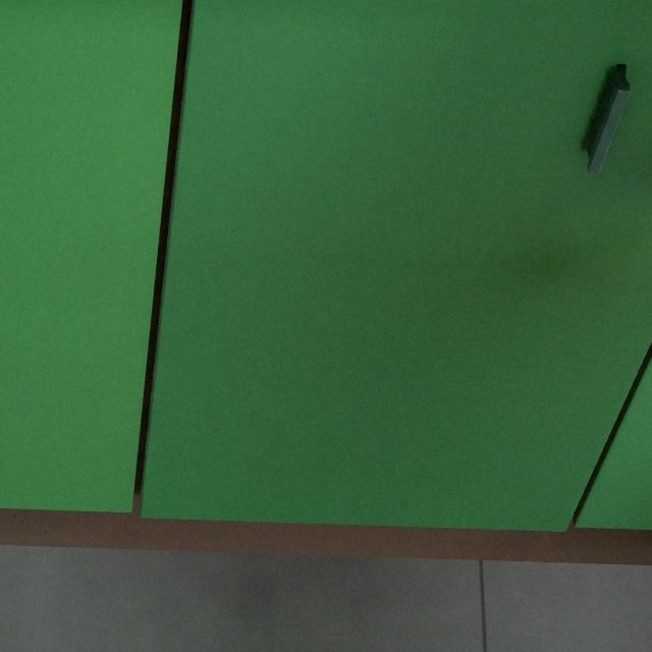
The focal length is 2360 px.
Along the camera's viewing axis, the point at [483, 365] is 1.55 m out.
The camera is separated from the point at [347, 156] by 1.35 m.
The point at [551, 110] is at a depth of 1.31 m.
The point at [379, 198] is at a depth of 1.38 m.
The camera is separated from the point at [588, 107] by 1.31 m.
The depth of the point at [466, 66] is 1.28 m.
